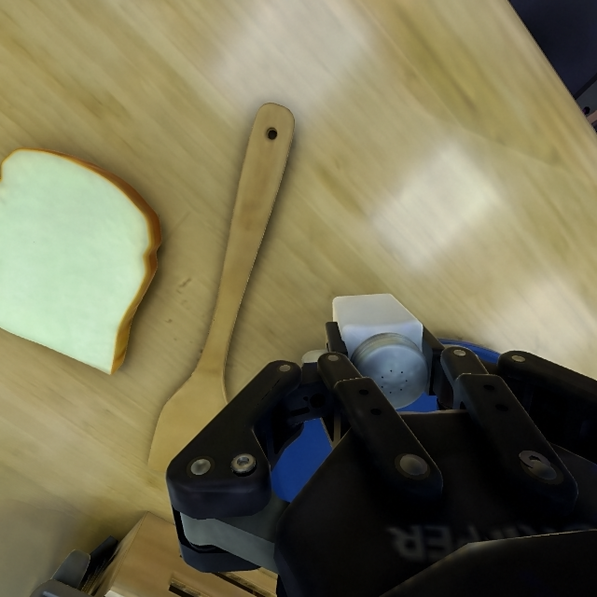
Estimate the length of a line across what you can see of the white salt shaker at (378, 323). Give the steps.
Real span ≈ 3.5 cm
Edge pixels: (338, 328), (417, 319)
Span in pixels = √((417 - 338)² + (328 - 319)²) = 80 px
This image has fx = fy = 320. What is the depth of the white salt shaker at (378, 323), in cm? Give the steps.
Depth = focal length × real span / span in pixels = 320 × 3.5 / 80 = 14.0 cm
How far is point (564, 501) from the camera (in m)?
0.061
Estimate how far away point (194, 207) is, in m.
0.217
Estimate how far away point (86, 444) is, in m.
0.283
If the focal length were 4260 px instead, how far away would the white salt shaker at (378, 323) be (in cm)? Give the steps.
Depth = focal length × real span / span in pixels = 4260 × 3.5 / 80 = 186.4 cm
